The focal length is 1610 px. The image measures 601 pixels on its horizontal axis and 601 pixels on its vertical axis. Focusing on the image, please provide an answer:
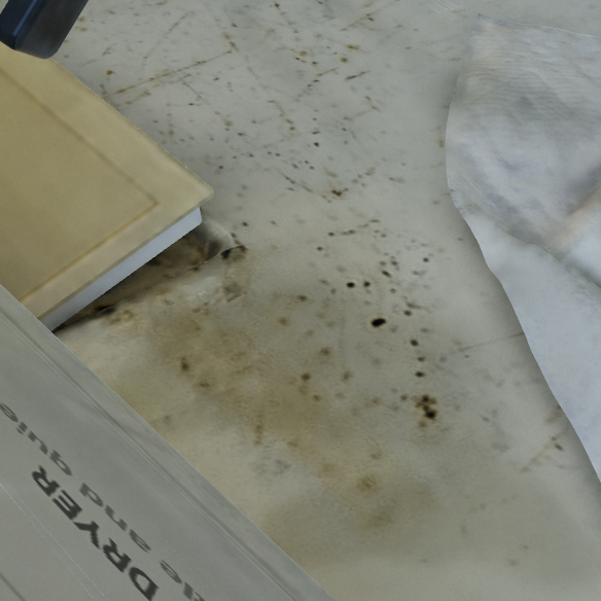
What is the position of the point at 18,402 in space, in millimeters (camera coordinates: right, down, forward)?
(-55, 20, 316)

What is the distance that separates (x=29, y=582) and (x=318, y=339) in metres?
0.24

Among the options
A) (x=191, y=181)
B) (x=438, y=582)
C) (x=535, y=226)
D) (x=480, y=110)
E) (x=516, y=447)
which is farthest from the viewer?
(x=480, y=110)

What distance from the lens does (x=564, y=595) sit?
1.350 ft

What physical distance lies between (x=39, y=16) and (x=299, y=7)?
0.30m

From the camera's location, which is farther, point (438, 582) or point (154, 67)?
point (154, 67)

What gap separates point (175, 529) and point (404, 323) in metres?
0.19

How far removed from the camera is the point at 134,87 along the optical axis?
0.57 m

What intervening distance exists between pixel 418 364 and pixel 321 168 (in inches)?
3.89

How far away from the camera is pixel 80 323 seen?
0.47 metres

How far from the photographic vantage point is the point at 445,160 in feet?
1.82

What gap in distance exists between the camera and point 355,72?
59.3cm

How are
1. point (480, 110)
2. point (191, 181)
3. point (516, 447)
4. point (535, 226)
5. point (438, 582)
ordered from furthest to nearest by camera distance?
1. point (480, 110)
2. point (535, 226)
3. point (191, 181)
4. point (516, 447)
5. point (438, 582)

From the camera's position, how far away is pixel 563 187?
21.51 inches

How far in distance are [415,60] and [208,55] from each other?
0.08 meters

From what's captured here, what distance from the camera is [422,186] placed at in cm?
54.1

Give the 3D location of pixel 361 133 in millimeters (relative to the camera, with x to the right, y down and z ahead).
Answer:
(21, -58, 562)

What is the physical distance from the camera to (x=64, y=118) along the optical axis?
514 mm

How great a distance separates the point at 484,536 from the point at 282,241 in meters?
0.13

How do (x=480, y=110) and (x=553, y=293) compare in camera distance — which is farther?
(x=480, y=110)

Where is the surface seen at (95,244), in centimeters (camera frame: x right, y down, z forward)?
(-6.1, -1.7, 48.0)

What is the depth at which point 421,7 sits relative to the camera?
635mm

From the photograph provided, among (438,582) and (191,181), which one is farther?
(191,181)
